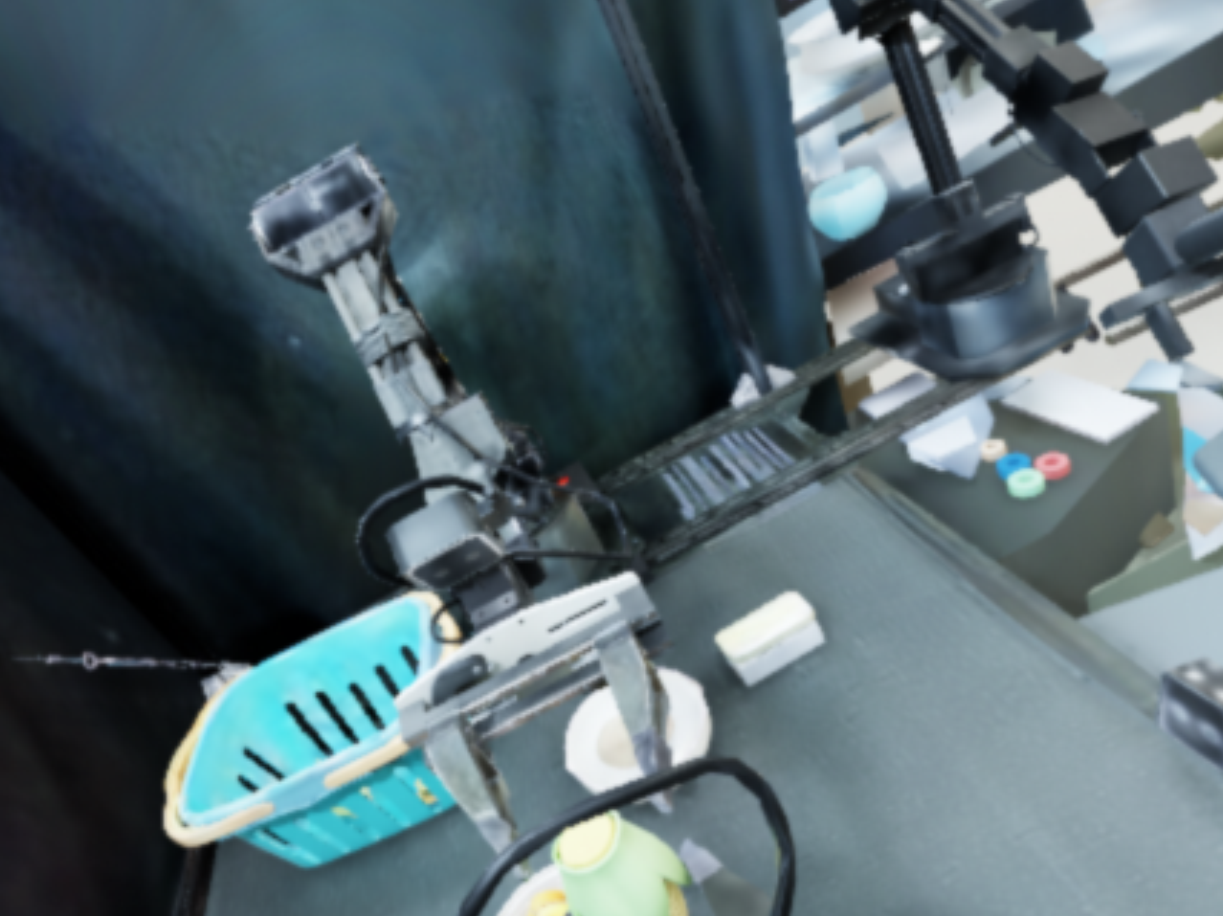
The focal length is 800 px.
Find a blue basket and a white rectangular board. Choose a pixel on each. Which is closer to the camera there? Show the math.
Blue basket: pixel (202, 762), depth ≈ 70.4 cm
White rectangular board: pixel (1052, 389), depth ≈ 107.2 cm
Depths: 70.4 < 107.2
Closer: blue basket
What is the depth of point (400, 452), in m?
0.965
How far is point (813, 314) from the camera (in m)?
0.985
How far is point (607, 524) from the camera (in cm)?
86.3
